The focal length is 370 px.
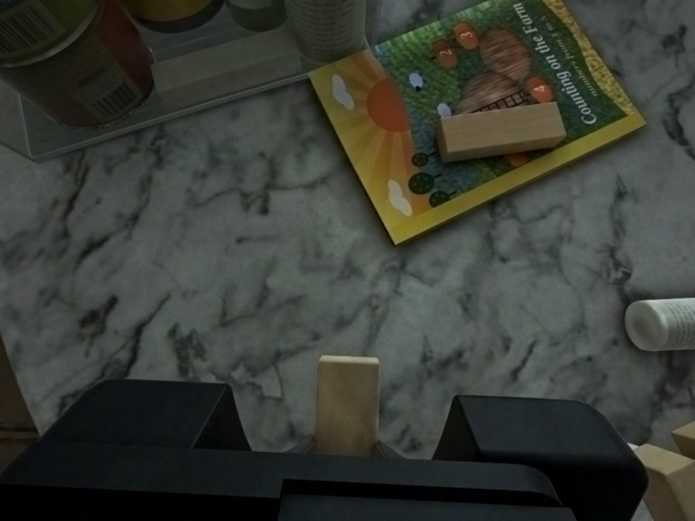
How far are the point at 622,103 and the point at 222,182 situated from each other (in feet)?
0.90

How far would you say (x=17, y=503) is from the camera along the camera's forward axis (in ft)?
0.12

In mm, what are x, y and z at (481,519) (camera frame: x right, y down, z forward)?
(13, 25, 36)

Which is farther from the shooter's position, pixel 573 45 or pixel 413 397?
pixel 573 45

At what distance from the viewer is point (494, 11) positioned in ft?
0.86

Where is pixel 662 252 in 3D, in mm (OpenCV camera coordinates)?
(202, -5, 237)

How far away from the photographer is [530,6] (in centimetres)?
26.3

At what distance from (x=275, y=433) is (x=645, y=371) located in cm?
22.3

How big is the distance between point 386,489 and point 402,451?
0.641 feet

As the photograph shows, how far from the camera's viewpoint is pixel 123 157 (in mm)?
250

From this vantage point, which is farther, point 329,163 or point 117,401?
point 329,163

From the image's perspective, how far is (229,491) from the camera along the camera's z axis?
0.04 metres

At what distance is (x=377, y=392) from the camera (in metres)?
0.15

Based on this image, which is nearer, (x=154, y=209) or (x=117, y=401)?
(x=117, y=401)

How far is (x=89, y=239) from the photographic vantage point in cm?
23.7

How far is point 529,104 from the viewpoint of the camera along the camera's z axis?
0.25 m

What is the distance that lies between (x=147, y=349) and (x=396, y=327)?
0.496ft
